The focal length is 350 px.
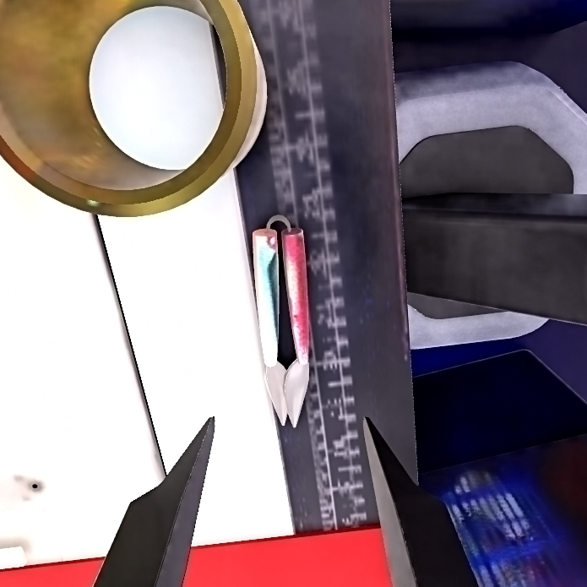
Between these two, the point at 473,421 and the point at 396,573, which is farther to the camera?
the point at 473,421

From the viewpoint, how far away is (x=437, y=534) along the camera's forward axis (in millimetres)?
93

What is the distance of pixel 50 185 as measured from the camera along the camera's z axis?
0.092 meters

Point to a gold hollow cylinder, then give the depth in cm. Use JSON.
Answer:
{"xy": [52, 140], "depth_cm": 9.7}

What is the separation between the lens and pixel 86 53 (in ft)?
0.352

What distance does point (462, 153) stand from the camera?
49.2cm

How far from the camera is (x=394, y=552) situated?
0.101 meters

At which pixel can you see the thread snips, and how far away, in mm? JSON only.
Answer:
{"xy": [265, 241], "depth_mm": 139}

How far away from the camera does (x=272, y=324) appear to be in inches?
6.24

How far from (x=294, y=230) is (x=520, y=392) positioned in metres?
0.962

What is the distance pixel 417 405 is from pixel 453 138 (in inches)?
27.01

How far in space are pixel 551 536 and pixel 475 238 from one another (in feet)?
1.732

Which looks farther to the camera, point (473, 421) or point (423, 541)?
point (473, 421)

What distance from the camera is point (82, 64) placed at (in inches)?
4.27

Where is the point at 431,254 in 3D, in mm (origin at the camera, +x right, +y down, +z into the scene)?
(187, -70, 474)

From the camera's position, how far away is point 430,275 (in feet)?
1.609

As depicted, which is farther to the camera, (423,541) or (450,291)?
(450,291)

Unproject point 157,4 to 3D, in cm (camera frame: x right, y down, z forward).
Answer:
(-5.0, -10.6, 10.1)

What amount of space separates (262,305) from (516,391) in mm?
955
